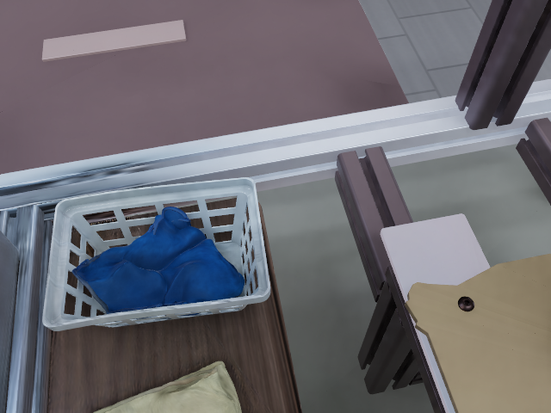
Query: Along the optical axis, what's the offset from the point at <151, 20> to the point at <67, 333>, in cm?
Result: -42 centimetres
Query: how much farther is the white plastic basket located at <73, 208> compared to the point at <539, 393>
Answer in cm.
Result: 12 centimetres
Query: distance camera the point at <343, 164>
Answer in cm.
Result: 42 centimetres
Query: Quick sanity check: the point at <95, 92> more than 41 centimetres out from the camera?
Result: yes
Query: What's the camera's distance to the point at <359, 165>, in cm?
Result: 42 centimetres
